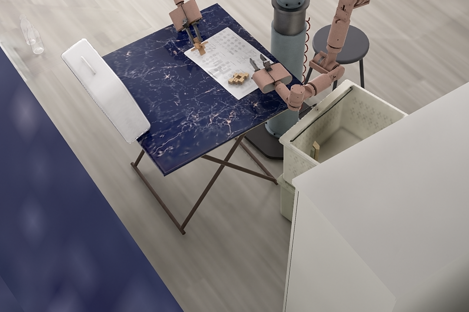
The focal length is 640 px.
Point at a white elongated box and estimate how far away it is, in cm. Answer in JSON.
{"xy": [120, 98], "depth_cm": 255.9}
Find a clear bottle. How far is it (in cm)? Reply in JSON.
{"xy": [32, 38], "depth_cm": 419.2}
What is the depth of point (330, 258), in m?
2.181
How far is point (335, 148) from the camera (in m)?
3.285
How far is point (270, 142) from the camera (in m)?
3.702
